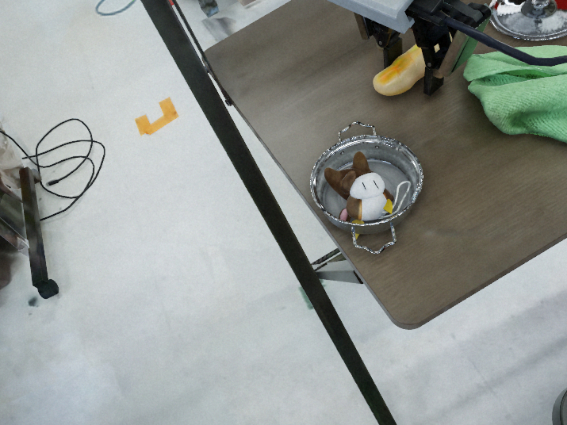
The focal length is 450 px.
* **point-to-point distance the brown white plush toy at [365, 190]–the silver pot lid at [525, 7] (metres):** 0.31
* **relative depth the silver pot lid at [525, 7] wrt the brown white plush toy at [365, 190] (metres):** 0.12
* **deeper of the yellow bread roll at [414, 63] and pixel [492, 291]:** pixel [492, 291]
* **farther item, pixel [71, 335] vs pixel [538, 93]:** pixel [71, 335]
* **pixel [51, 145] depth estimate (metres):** 1.64
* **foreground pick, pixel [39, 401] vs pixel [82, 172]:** pixel [39, 401]
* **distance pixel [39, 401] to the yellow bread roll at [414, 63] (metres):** 1.21
